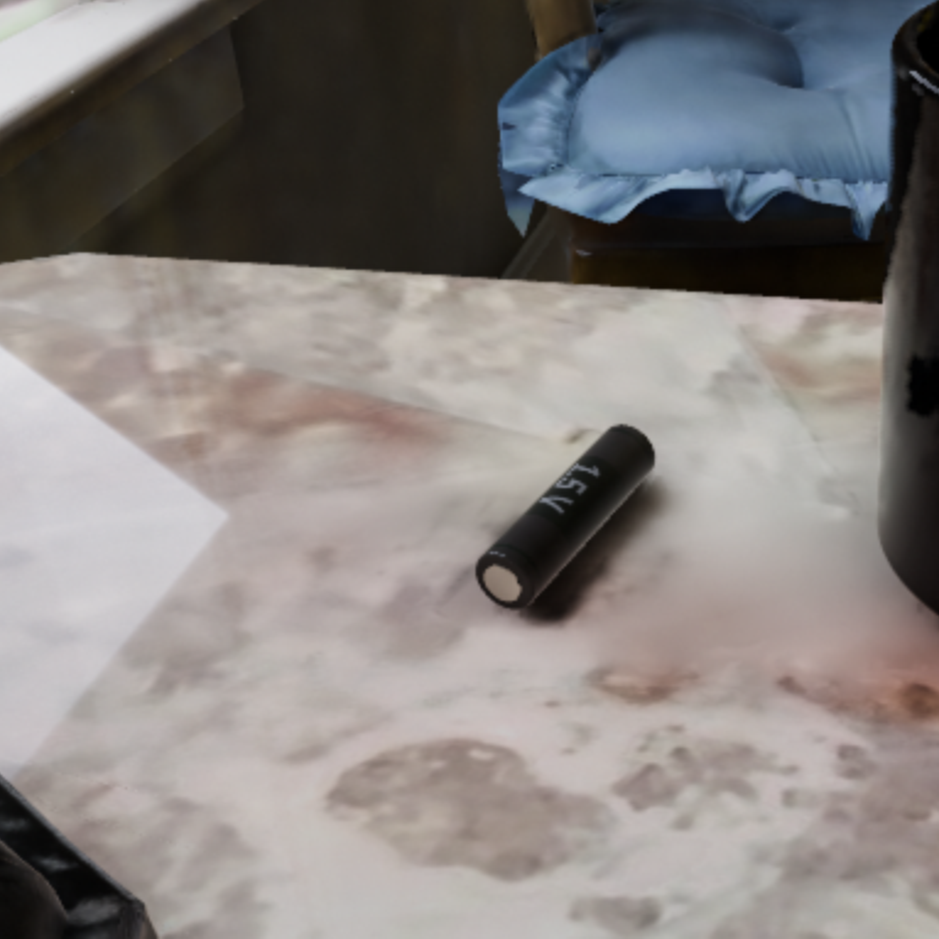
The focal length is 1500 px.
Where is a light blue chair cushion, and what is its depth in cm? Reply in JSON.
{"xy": [680, 121], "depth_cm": 75.9}
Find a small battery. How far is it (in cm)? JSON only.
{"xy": [528, 543], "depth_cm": 27.1}
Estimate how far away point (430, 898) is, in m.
0.218
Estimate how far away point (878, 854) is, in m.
0.222
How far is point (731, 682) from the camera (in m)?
0.255
